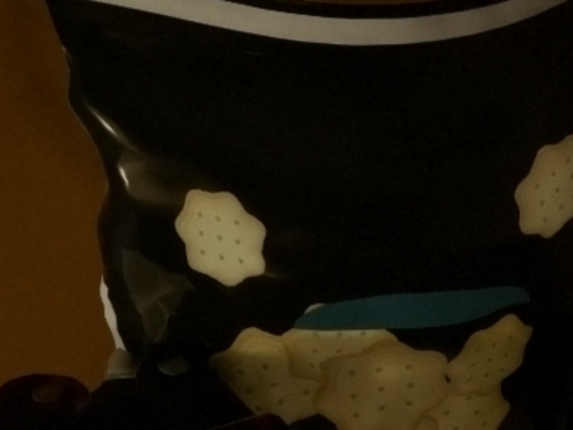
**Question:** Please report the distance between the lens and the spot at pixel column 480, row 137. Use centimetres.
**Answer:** It's about 12.2 centimetres away.

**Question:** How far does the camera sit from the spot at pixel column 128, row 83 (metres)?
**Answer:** About 0.118 metres.

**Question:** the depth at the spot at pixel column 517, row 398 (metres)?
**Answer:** Estimated at 0.140 metres.

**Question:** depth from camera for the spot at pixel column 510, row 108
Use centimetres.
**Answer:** Somewhere near 12.4 centimetres.

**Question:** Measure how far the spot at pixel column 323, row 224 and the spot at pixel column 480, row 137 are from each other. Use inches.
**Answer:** They're about 1.1 inches apart.

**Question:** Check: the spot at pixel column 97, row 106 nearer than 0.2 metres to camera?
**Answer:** yes

